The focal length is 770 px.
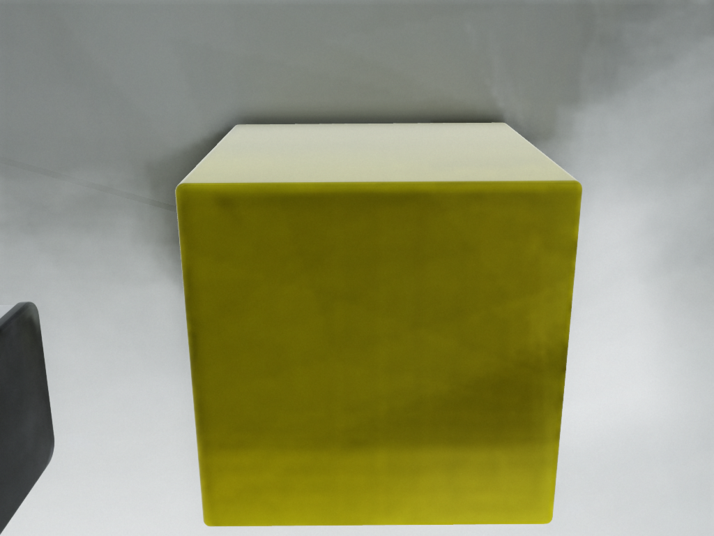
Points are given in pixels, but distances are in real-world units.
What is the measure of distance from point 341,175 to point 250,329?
0.074ft

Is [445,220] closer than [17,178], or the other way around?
[445,220]

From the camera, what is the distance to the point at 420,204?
0.305ft

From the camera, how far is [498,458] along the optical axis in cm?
10.4

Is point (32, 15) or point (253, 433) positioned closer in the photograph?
point (253, 433)

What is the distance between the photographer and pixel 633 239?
146mm

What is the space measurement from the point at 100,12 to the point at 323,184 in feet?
0.216

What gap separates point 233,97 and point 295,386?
0.060m

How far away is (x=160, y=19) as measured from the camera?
13.3 cm

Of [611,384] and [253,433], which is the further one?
[611,384]

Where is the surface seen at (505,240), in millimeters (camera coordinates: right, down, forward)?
(18, -3, 94)

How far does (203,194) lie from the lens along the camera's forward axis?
0.303 ft

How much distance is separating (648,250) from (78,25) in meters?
0.111

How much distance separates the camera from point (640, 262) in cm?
14.7

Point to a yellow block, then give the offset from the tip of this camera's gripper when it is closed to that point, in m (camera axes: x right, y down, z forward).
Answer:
[339, 335], offset (-0.006, -0.001, -0.010)

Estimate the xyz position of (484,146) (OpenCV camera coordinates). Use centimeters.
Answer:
(1.9, -1.8, 11.5)

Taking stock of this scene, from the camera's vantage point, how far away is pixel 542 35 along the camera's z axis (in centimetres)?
13.4

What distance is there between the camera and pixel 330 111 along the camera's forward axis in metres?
0.138
